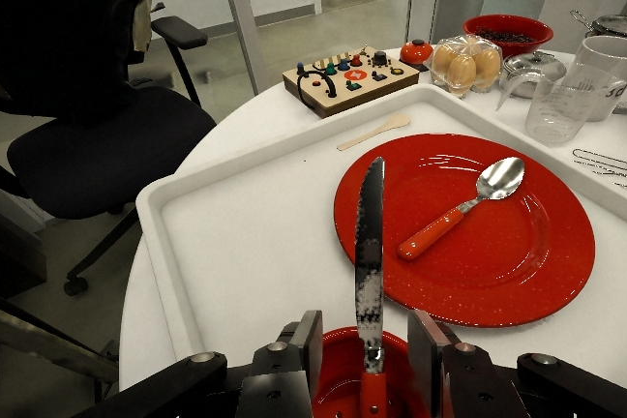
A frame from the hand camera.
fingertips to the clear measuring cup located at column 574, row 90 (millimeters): 398
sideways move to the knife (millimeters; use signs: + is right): +7
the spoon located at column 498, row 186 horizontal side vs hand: right
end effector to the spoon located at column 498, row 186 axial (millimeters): 233
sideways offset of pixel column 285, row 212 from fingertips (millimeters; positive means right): -81
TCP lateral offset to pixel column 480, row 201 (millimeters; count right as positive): +142
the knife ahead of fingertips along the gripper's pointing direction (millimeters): 50
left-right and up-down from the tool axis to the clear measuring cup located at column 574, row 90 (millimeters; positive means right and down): [+257, -197]
